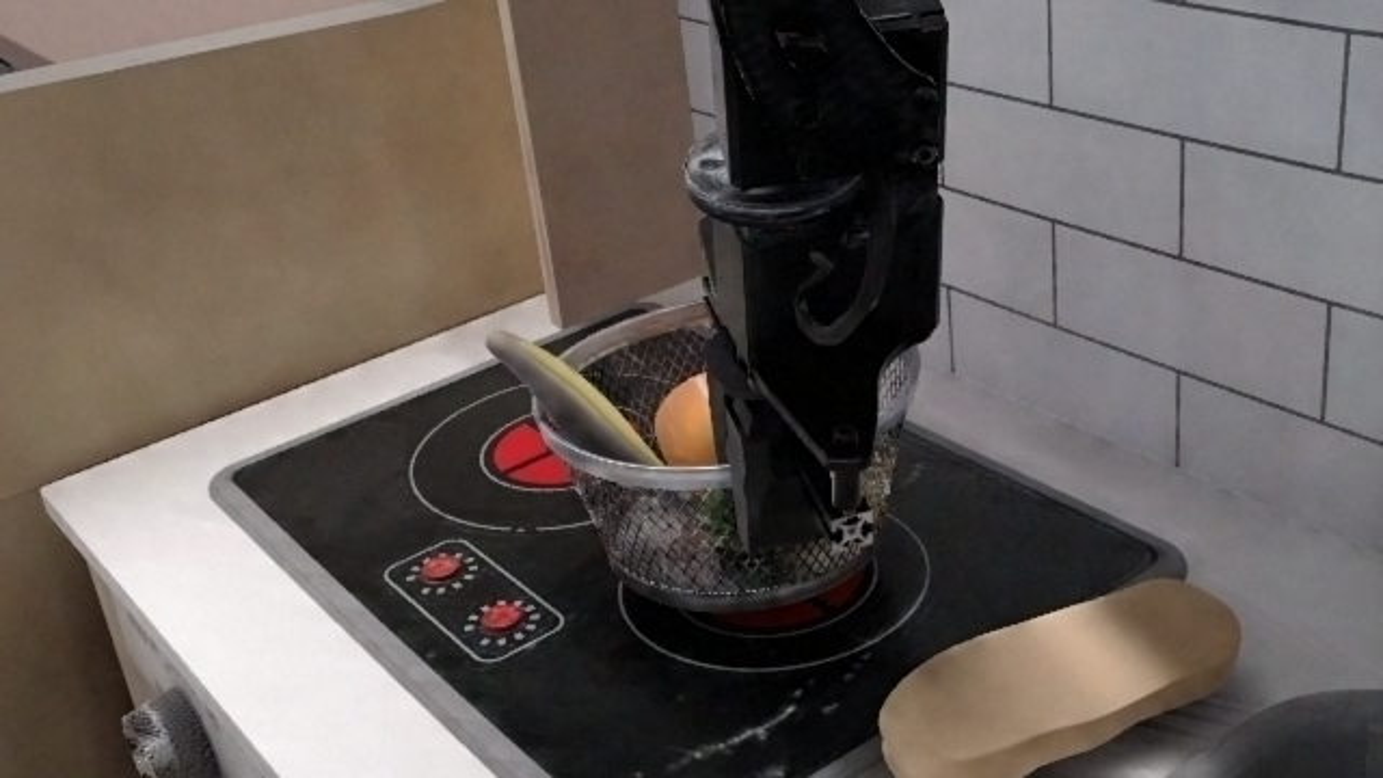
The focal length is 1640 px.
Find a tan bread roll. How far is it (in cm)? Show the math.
Pixel: (1085, 701)
Opposite edges: (1033, 618), (1086, 751)
Size in the image = √((1086 - 1033)² + (751 - 618)²) = 143 px
Actual size ≈ 3.4 cm
Depth = focal length × actual size / size in the image = 1640 × 3.4 / 143 = 39.0 cm
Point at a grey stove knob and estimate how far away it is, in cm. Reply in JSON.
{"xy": [171, 744], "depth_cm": 53.0}
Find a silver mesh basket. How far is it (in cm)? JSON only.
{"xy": [679, 575], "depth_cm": 45.9}
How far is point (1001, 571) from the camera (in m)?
0.468
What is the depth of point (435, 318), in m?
0.671
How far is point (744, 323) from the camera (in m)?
0.367
